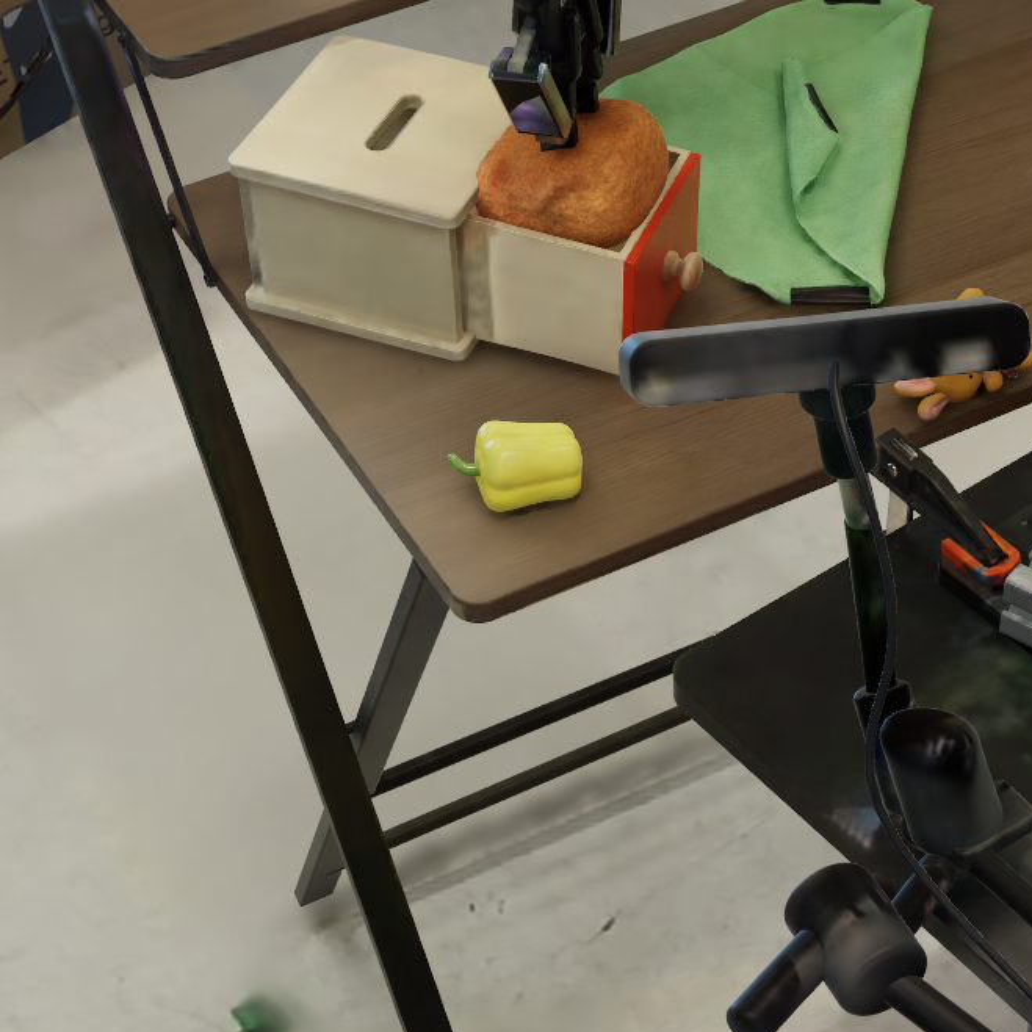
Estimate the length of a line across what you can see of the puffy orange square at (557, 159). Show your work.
Real size: about 10.3 cm
Edge pixels: (495, 143), (663, 187)
Size in pixels = sqrt((663 - 495)^2 + (187 - 143)^2) = 174 px
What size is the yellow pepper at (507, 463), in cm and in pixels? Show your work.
Real size: about 6.8 cm
Edge pixels: (462, 473), (580, 449)
Size in pixels = sqrt((580 - 462)^2 + (473 - 449)^2) = 120 px
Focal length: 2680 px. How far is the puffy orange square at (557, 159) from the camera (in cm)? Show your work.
Depth = focal length * real size / size in pixels = 2680 * 10.3 / 174 = 158.6 cm
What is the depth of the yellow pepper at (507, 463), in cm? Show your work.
Depth = focal length * real size / size in pixels = 2680 * 6.8 / 120 = 151.9 cm
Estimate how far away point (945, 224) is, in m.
1.698
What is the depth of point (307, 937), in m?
2.213
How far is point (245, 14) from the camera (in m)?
1.663
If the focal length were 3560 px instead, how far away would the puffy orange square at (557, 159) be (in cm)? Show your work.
Depth = focal length * real size / size in pixels = 3560 * 10.3 / 174 = 210.7 cm
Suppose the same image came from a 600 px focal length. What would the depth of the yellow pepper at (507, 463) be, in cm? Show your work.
Depth = focal length * real size / size in pixels = 600 * 6.8 / 120 = 34.0 cm
